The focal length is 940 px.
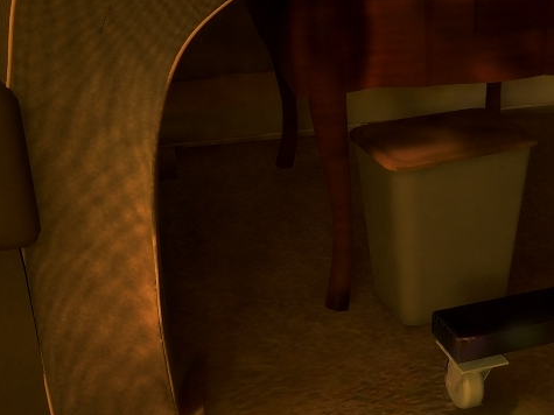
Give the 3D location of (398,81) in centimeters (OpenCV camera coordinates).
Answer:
(15.7, -16.4, 121.7)

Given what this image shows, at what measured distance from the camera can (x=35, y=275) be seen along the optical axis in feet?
3.113

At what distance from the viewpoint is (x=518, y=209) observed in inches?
50.15

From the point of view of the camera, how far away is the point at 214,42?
192.3 cm

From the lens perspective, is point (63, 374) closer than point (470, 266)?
Yes

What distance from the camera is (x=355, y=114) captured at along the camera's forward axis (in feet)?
6.616

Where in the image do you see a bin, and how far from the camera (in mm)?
(455,223), 1242 mm

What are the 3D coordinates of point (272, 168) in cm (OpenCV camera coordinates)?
(-0.9, -7.7, 185.8)

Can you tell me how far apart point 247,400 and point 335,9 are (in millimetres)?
493

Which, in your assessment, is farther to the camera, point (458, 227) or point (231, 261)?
point (231, 261)

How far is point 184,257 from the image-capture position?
5.021ft

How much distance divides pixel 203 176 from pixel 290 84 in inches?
25.24

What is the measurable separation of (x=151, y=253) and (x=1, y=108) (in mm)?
203

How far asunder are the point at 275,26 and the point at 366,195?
0.863ft

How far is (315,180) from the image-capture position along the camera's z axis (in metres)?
1.792

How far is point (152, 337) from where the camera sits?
98.0 centimetres

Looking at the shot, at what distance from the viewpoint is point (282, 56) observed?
1.263 m

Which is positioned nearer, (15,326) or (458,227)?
(15,326)
